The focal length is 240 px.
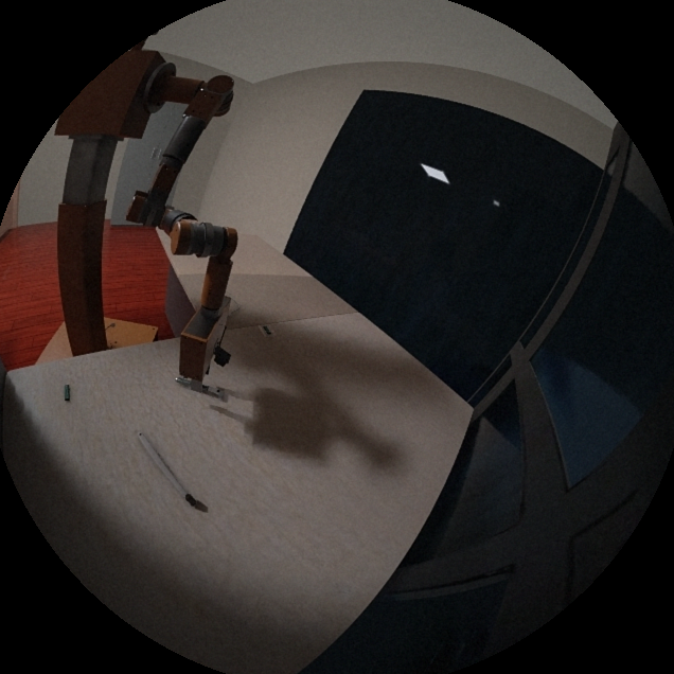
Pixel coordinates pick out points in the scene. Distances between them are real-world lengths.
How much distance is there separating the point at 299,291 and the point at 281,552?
104.4 cm

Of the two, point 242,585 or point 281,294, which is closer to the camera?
point 242,585

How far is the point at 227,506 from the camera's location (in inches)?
12.23

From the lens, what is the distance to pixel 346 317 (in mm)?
1142

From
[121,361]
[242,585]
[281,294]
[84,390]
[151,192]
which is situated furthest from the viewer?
[281,294]

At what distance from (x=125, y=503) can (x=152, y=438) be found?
140 millimetres

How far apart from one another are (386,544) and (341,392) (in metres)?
0.428

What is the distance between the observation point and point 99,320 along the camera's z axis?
625mm

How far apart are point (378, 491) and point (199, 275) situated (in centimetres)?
97.5

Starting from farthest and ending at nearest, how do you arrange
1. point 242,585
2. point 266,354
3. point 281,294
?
point 281,294
point 266,354
point 242,585

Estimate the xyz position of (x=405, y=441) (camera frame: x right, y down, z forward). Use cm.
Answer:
(19.3, 29.4, 62.8)

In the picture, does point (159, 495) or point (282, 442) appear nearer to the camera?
point (159, 495)

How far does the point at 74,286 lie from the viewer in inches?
17.94

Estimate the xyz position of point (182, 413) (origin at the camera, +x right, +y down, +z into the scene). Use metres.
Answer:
(-0.311, 0.155, 0.408)

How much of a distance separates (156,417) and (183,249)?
0.329 metres

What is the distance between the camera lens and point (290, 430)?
50.8 cm

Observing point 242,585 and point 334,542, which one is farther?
point 334,542

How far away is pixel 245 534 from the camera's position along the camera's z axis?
28.3 cm

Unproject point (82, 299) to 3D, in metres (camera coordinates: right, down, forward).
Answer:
(-0.855, -0.126, 0.492)

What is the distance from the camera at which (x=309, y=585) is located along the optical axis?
24.3 centimetres

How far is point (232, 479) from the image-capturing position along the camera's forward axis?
35.6 centimetres

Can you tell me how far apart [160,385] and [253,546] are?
373mm

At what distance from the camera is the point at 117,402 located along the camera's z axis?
0.335m
